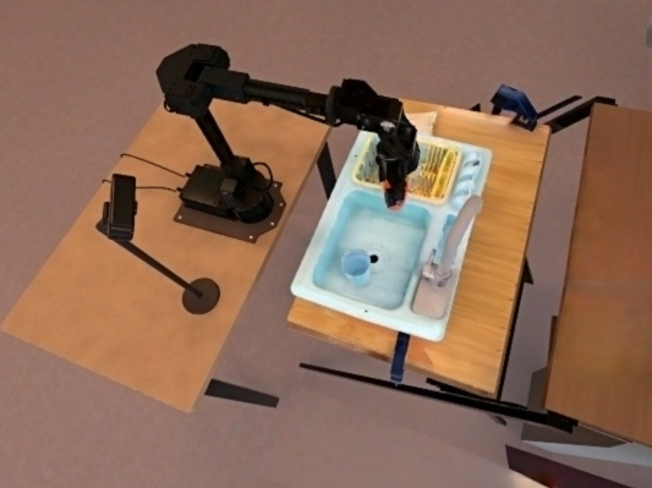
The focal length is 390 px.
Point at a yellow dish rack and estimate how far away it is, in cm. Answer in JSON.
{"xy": [439, 186], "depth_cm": 76.7}
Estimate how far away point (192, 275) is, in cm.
81.5
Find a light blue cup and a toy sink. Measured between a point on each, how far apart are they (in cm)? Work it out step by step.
Light blue cup: at (352, 259), depth ≈ 70.3 cm
Toy sink: at (420, 241), depth ≈ 74.7 cm
Gap across the image ≈ 13.3 cm
Depth gap = 74.7 - 70.3 = 4.4 cm
Distance = √(gap across the image² + depth gap²) = √(13.3² + 4.4²) = 14.0 cm
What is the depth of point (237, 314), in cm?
77.2
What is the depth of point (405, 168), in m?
0.55
